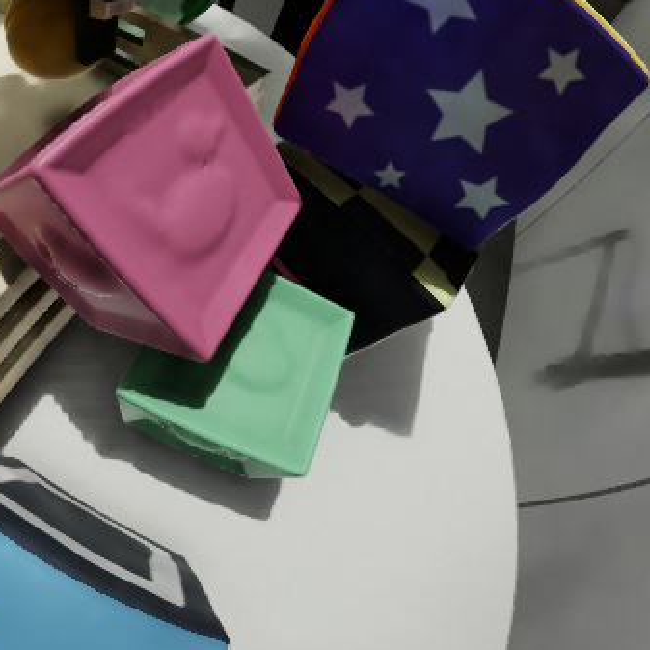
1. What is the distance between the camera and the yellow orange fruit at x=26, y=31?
9.5 cm
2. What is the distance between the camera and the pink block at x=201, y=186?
7.4 cm
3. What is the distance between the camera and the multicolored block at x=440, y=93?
8.0 cm
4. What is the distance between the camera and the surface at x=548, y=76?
6.8 cm
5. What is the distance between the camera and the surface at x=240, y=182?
8.6 cm
